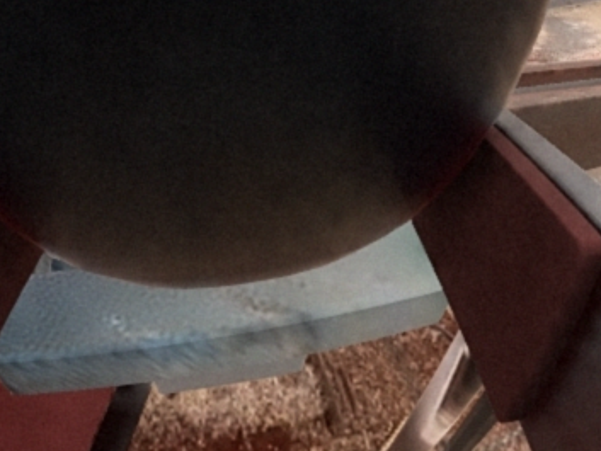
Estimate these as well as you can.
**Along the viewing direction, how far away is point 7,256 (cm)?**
5.8 cm

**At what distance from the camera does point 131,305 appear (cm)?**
12.6 cm

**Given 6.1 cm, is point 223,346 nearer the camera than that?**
nope

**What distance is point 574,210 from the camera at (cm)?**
4.3 cm

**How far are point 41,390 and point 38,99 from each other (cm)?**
12.0 cm

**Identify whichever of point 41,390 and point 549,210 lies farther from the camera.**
point 41,390

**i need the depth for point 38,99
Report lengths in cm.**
3.1 cm

